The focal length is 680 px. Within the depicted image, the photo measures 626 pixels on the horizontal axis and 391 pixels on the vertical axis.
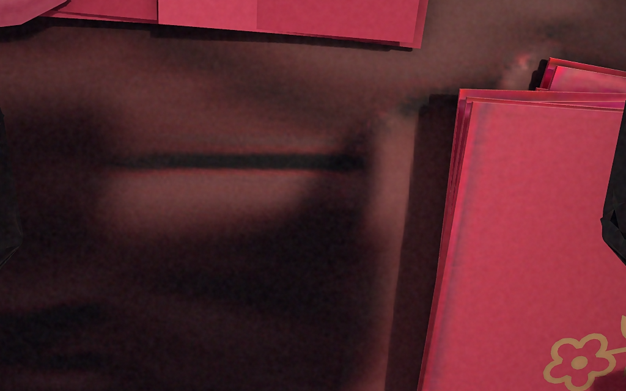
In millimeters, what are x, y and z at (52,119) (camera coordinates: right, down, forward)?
(-73, -21, 190)

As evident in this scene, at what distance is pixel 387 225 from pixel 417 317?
0.034m

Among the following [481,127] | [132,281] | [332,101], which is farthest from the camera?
[132,281]

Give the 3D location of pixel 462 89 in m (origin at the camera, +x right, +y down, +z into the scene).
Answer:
(0.038, -0.027, 0.170)

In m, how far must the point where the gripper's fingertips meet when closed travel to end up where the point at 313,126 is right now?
0.100

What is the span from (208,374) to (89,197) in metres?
0.071

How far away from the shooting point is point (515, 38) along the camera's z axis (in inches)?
7.12

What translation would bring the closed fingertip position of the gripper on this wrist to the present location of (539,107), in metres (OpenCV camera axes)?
(0.054, -0.017, 0.067)

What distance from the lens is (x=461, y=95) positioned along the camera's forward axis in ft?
0.559

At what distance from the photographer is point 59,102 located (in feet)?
0.619

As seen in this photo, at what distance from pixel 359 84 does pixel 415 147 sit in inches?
0.97

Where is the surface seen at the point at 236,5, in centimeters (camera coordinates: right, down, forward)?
(-1.8, -4.6, 16.2)

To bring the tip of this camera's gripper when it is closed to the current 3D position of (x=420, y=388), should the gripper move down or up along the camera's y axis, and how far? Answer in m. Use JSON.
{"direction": "down", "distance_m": 0.061}

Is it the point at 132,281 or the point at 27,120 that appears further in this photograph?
the point at 132,281

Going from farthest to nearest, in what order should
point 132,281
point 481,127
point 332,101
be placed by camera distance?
point 132,281 > point 332,101 > point 481,127

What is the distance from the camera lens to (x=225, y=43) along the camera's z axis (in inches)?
7.16

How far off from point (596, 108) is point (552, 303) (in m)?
0.055

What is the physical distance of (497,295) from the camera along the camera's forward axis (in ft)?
0.598

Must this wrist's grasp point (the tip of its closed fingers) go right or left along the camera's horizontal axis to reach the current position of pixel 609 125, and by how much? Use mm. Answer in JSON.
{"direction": "right", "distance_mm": 71}

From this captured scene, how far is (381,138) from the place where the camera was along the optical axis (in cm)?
19.2

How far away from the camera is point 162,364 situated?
22.3cm

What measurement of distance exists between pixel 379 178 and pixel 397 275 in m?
0.033

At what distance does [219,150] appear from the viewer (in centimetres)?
19.4

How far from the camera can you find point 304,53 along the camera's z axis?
0.600 ft

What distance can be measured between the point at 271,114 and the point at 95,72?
0.049 meters

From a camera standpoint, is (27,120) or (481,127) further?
(27,120)

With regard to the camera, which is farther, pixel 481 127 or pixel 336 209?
pixel 336 209
